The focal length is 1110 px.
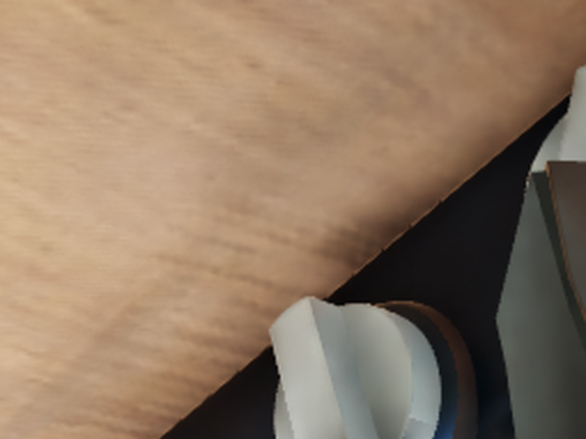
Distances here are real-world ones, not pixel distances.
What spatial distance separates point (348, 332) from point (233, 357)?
34 millimetres

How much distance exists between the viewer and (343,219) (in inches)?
6.45

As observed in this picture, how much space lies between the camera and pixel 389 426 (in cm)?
14.4

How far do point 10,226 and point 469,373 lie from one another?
0.211ft

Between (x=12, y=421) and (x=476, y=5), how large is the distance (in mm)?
102

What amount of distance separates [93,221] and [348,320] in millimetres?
38

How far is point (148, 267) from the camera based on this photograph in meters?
0.162

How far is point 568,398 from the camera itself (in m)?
0.085

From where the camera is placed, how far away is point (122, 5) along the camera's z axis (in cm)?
12.6

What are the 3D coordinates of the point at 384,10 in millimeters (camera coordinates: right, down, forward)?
(11, -26, 136)

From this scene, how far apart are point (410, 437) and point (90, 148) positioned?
5.5 centimetres

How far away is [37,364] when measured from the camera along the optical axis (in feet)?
0.569

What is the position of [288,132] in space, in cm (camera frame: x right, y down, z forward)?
(-0.1, -1.2, 14.8)

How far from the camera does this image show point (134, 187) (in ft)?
0.488

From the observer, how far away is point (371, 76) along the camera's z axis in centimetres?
14.4

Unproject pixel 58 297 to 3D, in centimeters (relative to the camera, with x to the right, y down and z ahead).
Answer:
(-3.4, 1.1, 16.2)

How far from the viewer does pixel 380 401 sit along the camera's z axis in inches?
5.78
